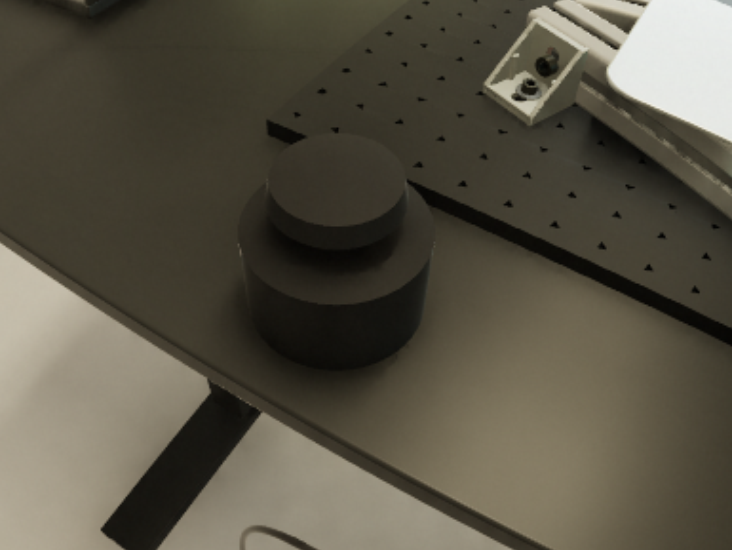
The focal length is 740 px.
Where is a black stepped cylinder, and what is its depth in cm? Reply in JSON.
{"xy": [297, 236], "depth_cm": 26.3}
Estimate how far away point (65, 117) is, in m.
0.39
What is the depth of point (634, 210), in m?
0.37
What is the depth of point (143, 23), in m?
0.46
